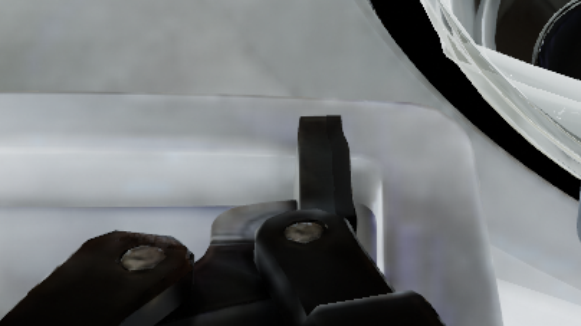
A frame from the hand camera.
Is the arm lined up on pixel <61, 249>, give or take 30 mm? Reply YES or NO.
NO
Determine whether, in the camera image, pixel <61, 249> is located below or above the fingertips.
below
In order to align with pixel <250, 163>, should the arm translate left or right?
left
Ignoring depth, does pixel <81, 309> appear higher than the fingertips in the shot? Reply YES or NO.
NO
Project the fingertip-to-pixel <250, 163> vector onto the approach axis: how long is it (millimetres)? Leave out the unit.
17
